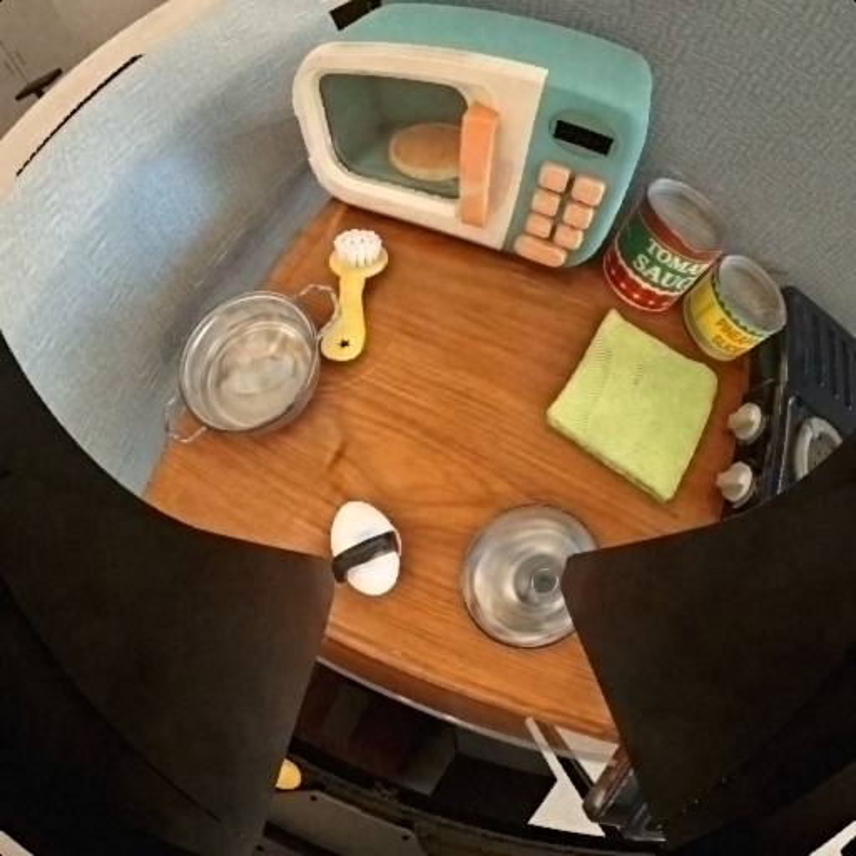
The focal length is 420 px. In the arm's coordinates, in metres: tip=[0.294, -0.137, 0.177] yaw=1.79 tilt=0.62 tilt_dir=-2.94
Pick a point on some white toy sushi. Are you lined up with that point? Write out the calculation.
White toy sushi: pixel (361, 555)
Where the gripper would land if lowered straight down: (435, 548)
Error right in the image ~ -0.039 m
Error up in the image ~ -0.002 m
Image right, in the arm's axes = (cos(yaw), sin(yaw)) = (cos(1.79), sin(1.79)) = (-0.217, 0.976)
Image up, in the arm's axes = (-sin(yaw), cos(yaw)) = (-0.976, -0.217)
Move = error right * image right + error up * image up = -0.039 * (-0.217, 0.976) + (-0.002) * (-0.976, -0.217) = (0.010, -0.038) m
Goal = tip + move = (0.294, -0.137) + (0.010, -0.038) = (0.304, -0.175) m
Length of the move = sqrt(0.010**2 + (-0.038)**2) = 0.039 m
Lined up (within 0.02 m)? 0.039 >= 0.02, so no
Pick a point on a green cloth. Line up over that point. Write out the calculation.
Green cloth: pixel (631, 373)
Where the gripper would land if lowered straight down: (435, 548)
Error right in the image ~ 0.135 m
Error up in the image ~ 0.111 m
Image right, in the arm's axes = (cos(yaw), sin(yaw)) = (cos(1.79), sin(1.79)) = (-0.217, 0.976)
Image up, in the arm's axes = (-sin(yaw), cos(yaw)) = (-0.976, -0.217)
Move = error right * image right + error up * image up = 0.135 * (-0.217, 0.976) + 0.111 * (-0.976, -0.217) = (-0.138, 0.108) m
Goal = tip + move = (0.294, -0.137) + (-0.138, 0.108) = (0.156, -0.029) m
Length of the move = sqrt((-0.138)**2 + 0.108**2) = 0.175 m
Lined up already (within 0.02 m)? 0.175 >= 0.02, so no
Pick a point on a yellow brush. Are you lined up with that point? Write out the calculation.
Yellow brush: pixel (358, 254)
Where the gripper would land if lowered straight down: (435, 548)
Error right in the image ~ -0.051 m
Error up in the image ~ 0.188 m
Image right, in the arm's axes = (cos(yaw), sin(yaw)) = (cos(1.79), sin(1.79)) = (-0.217, 0.976)
Image up, in the arm's axes = (-sin(yaw), cos(yaw)) = (-0.976, -0.217)
Move = error right * image right + error up * image up = -0.051 * (-0.217, 0.976) + 0.188 * (-0.976, -0.217) = (-0.172, -0.091) m
Goal = tip + move = (0.294, -0.137) + (-0.172, -0.091) = (0.122, -0.228) m
Length of the move = sqrt((-0.172)**2 + (-0.091)**2) = 0.195 m
Lined up (within 0.02 m)? 0.195 >= 0.02, so no
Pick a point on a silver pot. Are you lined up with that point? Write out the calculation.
Silver pot: pixel (248, 340)
Where the gripper would land if lowered straight down: (435, 548)
Error right in the image ~ -0.133 m
Error up in the image ~ 0.139 m
Image right, in the arm's axes = (cos(yaw), sin(yaw)) = (cos(1.79), sin(1.79)) = (-0.217, 0.976)
Image up, in the arm's axes = (-sin(yaw), cos(yaw)) = (-0.976, -0.217)
Move = error right * image right + error up * image up = -0.133 * (-0.217, 0.976) + 0.139 * (-0.976, -0.217) = (-0.107, -0.160) m
Goal = tip + move = (0.294, -0.137) + (-0.107, -0.160) = (0.187, -0.297) m
Length of the move = sqrt((-0.107)**2 + (-0.160)**2) = 0.192 m
Lined up (within 0.02 m)? 0.192 >= 0.02, so no
